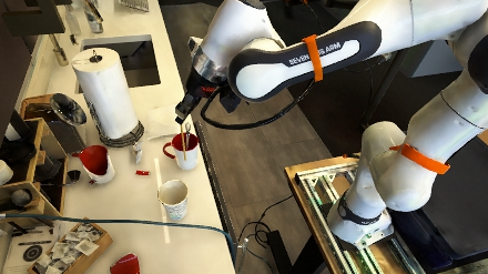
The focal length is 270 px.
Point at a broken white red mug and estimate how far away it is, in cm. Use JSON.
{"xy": [93, 165], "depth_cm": 94.2}
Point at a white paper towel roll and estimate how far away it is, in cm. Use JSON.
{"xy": [103, 83], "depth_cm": 85.1}
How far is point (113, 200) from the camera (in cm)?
89.5
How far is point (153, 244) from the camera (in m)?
0.807
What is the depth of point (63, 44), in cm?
151.2
